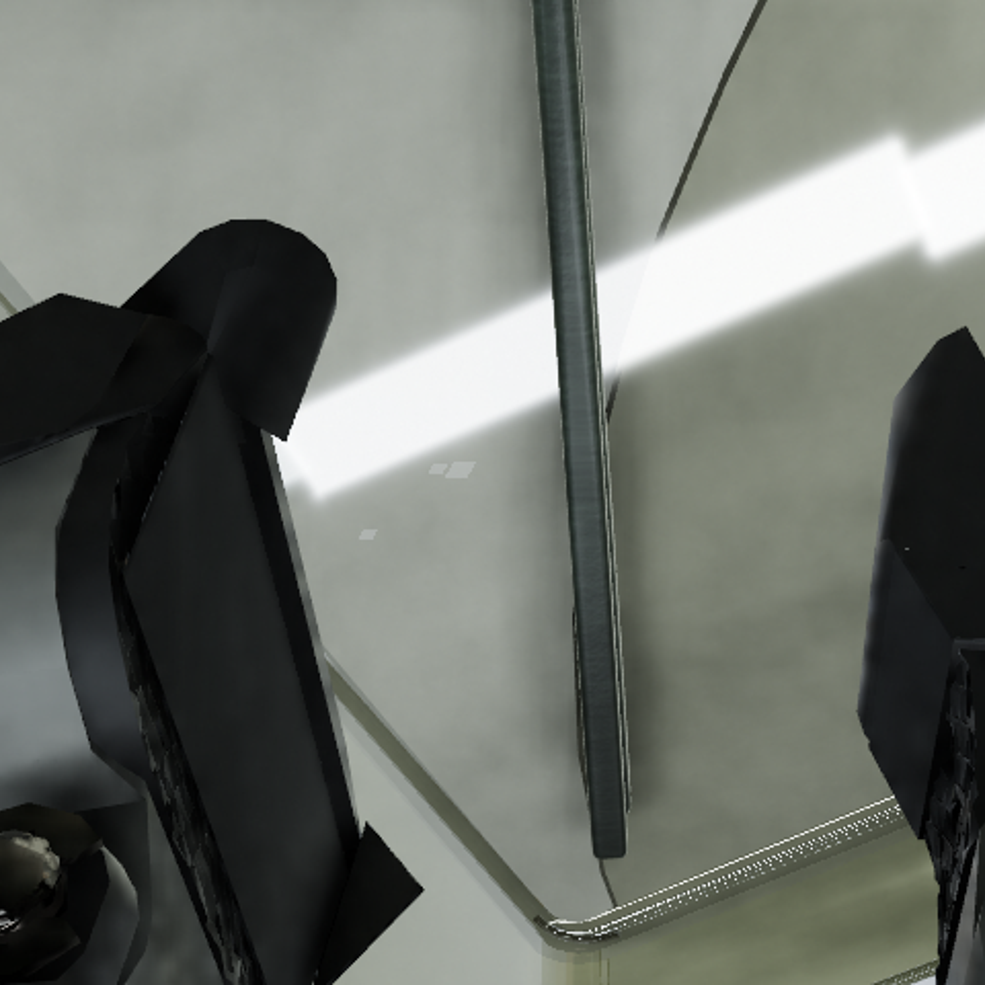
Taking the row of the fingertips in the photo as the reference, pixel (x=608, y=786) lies below it.
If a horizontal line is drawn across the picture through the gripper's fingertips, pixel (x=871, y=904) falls below it.
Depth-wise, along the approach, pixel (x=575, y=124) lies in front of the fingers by 2.8 inches.
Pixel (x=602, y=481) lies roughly 3.6 inches from the fingertips.
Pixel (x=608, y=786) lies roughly 5.1 inches from the fingertips.
